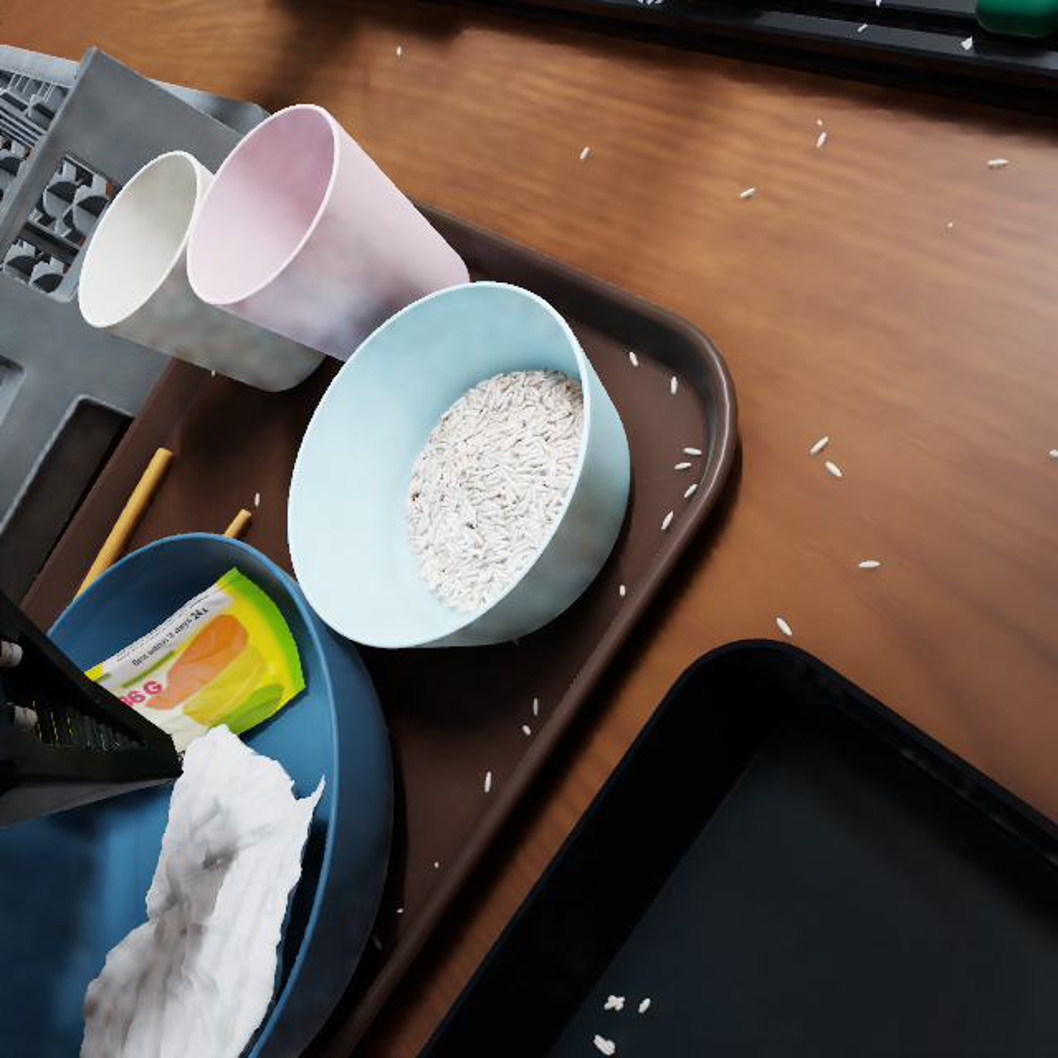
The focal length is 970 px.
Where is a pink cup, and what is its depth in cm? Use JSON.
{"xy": [300, 210], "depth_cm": 37.2}
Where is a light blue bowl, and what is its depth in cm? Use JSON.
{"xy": [438, 354], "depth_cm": 33.8}
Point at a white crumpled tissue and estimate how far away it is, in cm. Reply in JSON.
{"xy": [217, 949], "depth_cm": 28.8}
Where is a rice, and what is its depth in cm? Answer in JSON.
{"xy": [529, 486], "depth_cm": 31.4}
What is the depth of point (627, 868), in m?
0.250
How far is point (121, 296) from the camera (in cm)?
40.4
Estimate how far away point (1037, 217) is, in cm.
26.3
